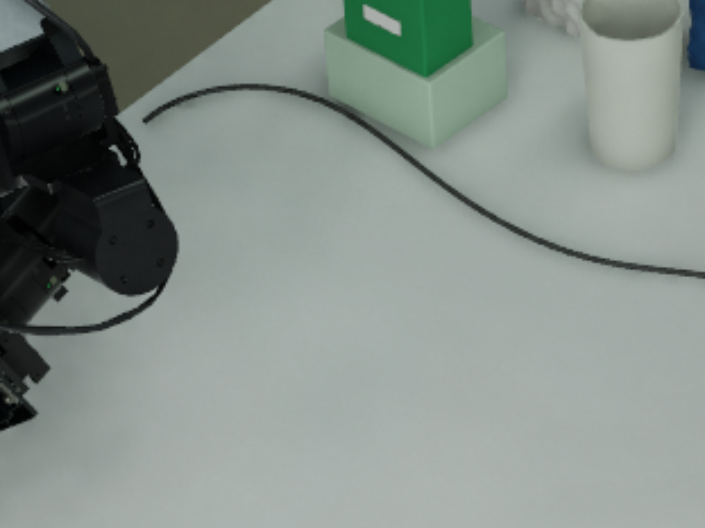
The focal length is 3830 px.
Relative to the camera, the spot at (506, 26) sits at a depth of 282 centimeters.
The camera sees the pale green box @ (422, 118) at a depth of 270 centimeters.
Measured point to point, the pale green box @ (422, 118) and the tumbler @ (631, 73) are 16 centimeters apart.
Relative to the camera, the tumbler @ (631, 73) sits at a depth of 262 centimeters.
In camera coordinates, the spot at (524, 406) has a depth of 249 centimeters.
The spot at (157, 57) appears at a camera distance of 407 centimeters.
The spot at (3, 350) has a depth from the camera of 234 centimeters.
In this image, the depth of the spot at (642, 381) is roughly 250 centimeters.
